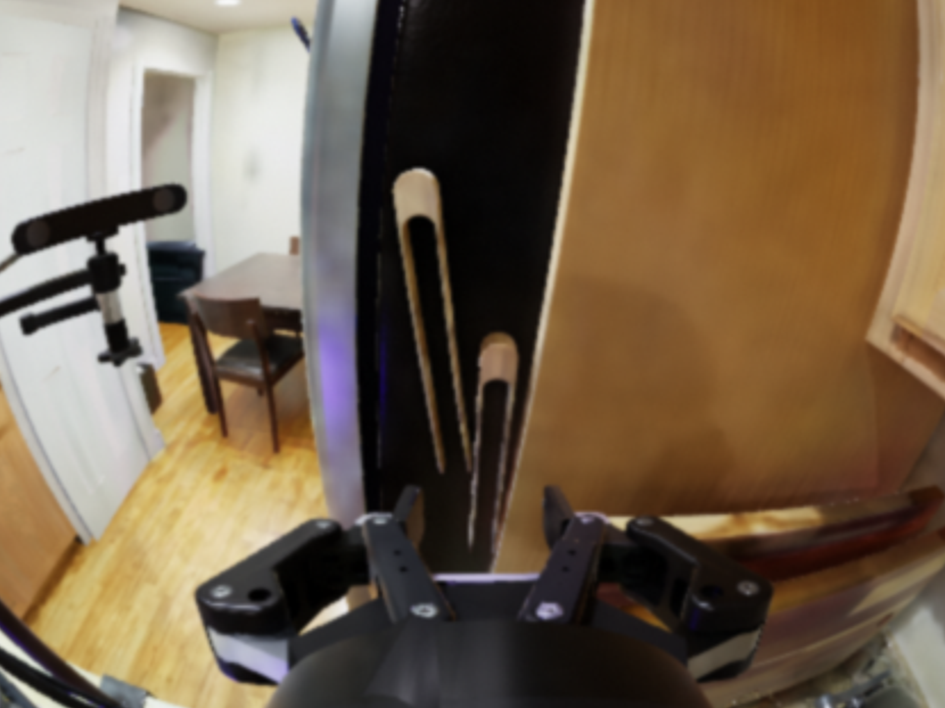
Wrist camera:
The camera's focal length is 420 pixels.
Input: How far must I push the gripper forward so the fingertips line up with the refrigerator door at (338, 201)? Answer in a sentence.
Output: The forward offset of the refrigerator door at (338, 201) from the gripper's fingertips along the tool axis is 8 centimeters.
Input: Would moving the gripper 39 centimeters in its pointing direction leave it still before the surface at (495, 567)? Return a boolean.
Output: false
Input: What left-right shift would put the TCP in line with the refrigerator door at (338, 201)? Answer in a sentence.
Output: The left-right offset of the refrigerator door at (338, 201) with respect to the end effector is 9 centimeters left.
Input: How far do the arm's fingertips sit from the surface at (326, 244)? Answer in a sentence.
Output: From the fingertips, the distance to the surface at (326, 244) comes to 19 centimeters.
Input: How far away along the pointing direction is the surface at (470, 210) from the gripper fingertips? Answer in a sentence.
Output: Along where the gripper points, the separation between its tips and the surface at (470, 210) is 8 centimeters.
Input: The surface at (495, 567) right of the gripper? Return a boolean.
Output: true
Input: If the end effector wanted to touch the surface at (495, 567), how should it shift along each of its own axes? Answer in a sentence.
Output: Using the gripper's own axes, the move from the fingertips to the surface at (495, 567) is 1 centimeter right, 16 centimeters down and 20 centimeters forward.
